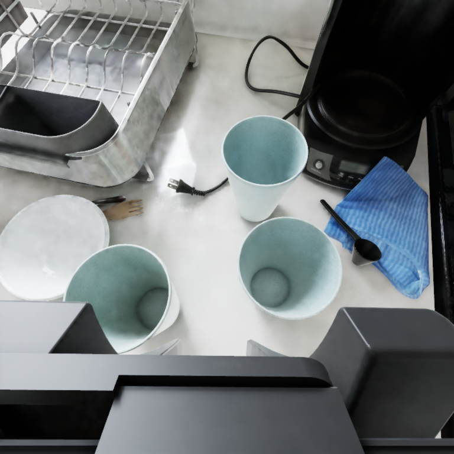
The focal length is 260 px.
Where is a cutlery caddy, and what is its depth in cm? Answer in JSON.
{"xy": [67, 117], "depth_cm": 30.0}
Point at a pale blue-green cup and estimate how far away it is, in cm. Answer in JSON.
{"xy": [294, 264], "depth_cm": 30.8}
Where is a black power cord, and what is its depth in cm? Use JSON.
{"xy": [187, 188], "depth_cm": 37.5}
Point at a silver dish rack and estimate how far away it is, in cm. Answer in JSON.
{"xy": [134, 64], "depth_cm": 48.3}
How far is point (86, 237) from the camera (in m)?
0.370
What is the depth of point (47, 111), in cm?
29.8
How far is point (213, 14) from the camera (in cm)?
51.1
